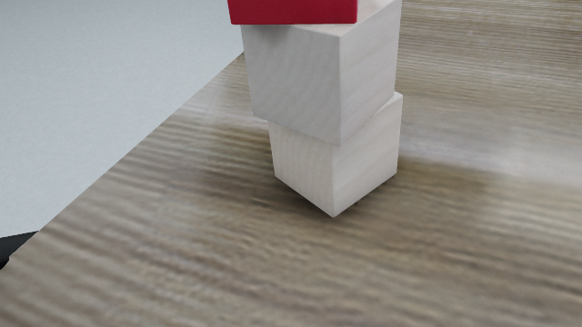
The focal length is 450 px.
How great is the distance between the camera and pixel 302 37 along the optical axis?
101mm

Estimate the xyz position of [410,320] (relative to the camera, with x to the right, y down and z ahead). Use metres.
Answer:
(0.029, 0.038, 0.109)

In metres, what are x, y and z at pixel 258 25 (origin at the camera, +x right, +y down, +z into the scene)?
(-0.008, -0.033, 0.107)

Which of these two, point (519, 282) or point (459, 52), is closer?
point (519, 282)

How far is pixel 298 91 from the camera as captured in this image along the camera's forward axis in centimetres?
11.1

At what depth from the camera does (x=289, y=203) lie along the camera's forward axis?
144mm

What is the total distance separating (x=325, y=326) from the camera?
0.11 meters

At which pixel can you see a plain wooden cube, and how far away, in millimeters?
[358, 71], 107 millimeters

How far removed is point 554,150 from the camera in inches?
6.08

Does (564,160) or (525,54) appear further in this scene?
(525,54)

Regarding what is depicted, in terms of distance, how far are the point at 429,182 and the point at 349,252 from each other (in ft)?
0.13

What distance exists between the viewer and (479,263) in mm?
120

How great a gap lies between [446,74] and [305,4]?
0.409 ft

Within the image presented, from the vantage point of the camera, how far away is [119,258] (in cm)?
13.1

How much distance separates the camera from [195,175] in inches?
6.24

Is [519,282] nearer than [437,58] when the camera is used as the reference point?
Yes

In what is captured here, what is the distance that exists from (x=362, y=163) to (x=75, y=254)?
0.293 ft

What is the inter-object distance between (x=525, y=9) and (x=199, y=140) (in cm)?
20.0
